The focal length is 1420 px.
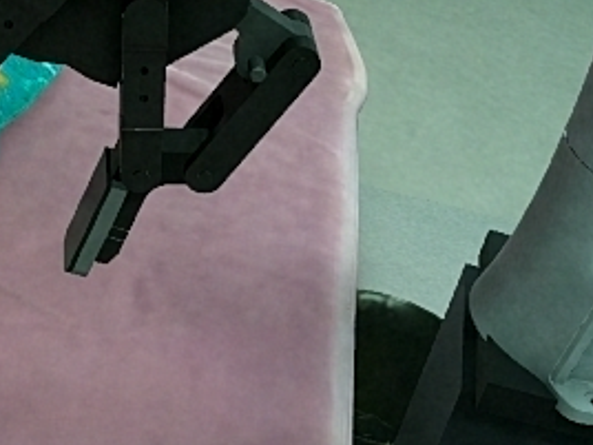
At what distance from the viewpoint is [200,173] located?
43.7cm

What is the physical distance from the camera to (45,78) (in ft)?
3.404

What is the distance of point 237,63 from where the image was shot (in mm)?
426

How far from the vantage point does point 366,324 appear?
1.721m

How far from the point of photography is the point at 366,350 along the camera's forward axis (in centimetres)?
174.0

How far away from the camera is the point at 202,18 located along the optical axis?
40.9 centimetres
